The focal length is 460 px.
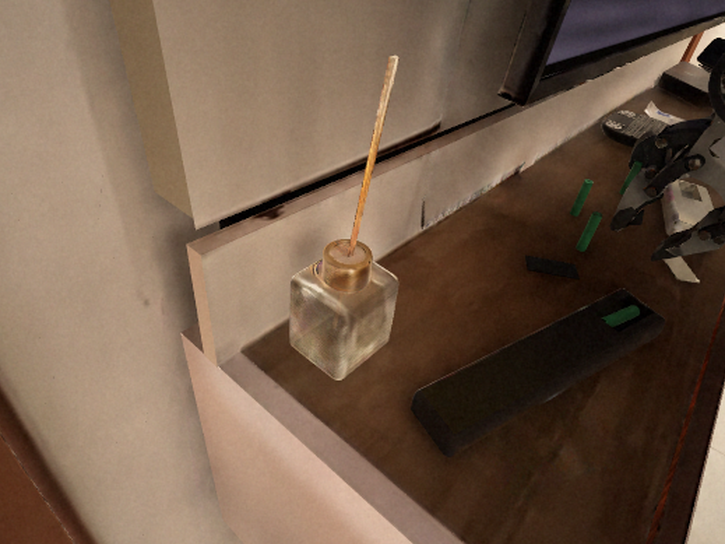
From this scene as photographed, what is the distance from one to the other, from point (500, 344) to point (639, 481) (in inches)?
4.94

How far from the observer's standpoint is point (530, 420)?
30.6 cm

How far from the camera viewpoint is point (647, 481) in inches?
10.98

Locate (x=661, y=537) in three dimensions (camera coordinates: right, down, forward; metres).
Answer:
(0.172, 0.152, 0.256)

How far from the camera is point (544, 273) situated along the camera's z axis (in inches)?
17.20

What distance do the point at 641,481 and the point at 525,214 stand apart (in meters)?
0.31

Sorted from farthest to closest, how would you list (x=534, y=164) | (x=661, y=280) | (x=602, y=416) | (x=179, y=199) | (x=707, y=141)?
(x=534, y=164)
(x=661, y=280)
(x=602, y=416)
(x=707, y=141)
(x=179, y=199)

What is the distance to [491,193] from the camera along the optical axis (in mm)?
551

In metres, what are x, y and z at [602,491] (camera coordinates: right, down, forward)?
(0.146, 0.133, 0.272)

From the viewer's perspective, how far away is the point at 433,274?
1.372 ft

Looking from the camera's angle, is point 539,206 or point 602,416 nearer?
point 602,416

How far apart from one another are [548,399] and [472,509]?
10.2cm

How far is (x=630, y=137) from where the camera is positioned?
707mm

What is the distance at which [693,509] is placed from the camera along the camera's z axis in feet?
0.89

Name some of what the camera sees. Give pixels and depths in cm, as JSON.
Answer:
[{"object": "glass reed diffuser bottle", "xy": [341, 315], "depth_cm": 28.0}, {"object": "black remote control", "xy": [499, 400], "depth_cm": 29.4}, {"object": "black remote battery cover", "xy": [569, 272], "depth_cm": 43.9}]

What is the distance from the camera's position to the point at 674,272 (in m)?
0.46

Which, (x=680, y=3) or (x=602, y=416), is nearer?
(x=602, y=416)

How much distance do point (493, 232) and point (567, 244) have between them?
8.1 cm
